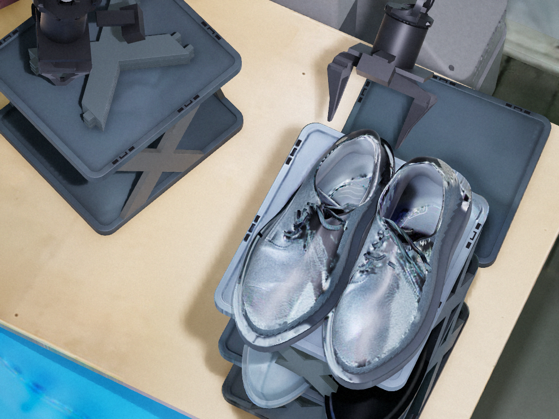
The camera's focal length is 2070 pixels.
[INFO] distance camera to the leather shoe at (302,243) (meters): 2.35
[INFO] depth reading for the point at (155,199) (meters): 2.84
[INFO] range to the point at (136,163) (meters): 2.71
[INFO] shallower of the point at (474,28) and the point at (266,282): point at (266,282)
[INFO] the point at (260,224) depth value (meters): 2.45
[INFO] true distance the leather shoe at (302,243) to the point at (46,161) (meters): 0.62
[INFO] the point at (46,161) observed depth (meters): 2.85
